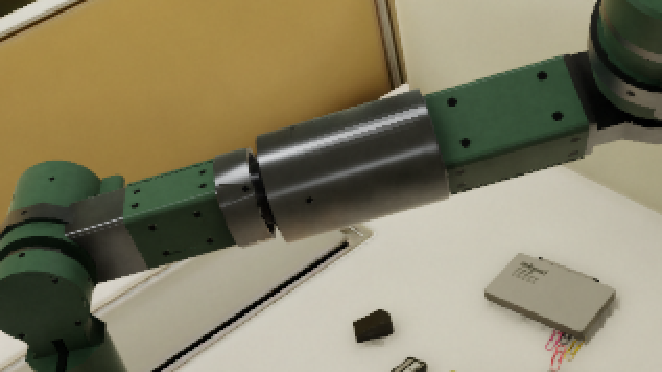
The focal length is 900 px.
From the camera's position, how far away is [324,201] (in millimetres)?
446

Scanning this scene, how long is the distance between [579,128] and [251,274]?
0.503 metres

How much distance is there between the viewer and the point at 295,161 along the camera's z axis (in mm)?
445

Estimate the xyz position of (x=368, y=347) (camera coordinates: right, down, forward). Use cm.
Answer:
(3.3, 14.2, 78.4)

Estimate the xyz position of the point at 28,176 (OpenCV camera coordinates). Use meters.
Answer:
(-0.170, -0.005, 0.501)

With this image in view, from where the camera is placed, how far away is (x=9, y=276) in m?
0.435

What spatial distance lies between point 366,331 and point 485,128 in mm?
370

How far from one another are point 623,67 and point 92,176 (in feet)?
0.958

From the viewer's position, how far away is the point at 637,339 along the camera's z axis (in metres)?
0.733

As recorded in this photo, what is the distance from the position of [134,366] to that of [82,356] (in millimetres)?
369

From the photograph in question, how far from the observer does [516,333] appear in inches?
30.05

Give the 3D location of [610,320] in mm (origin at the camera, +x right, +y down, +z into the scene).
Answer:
(234, 114, 754)

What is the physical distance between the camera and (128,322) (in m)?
0.869

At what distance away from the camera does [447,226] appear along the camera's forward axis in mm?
886

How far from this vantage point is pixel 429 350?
0.768 m

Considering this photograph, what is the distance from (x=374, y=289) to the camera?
0.838 metres

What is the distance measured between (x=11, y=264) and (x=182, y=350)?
1.320 ft

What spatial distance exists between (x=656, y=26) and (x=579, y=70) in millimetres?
96
